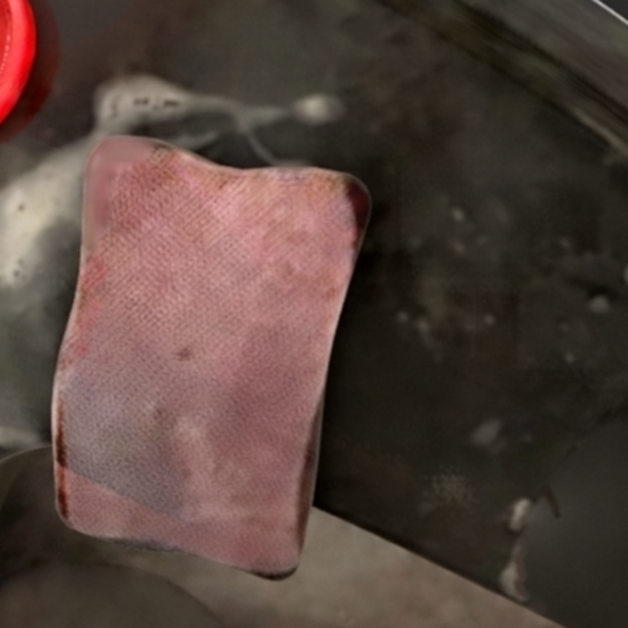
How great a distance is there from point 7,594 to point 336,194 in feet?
0.911

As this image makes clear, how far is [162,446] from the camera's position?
16.9cm

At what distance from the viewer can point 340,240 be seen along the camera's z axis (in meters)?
0.157

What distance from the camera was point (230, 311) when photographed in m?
0.162

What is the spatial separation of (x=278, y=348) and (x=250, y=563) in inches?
2.30

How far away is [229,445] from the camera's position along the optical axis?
168 mm

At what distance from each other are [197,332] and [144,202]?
0.033 m

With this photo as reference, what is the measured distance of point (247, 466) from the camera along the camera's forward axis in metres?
0.168

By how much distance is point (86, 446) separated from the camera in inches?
6.74

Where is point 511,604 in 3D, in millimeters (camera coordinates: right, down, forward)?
(96, 139, 304)

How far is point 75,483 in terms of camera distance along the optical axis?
17.3cm

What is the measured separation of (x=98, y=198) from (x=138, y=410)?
0.173 ft

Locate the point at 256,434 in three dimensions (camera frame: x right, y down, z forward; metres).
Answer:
(-0.014, 0.029, 0.167)

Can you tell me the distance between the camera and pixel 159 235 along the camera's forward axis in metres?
0.160
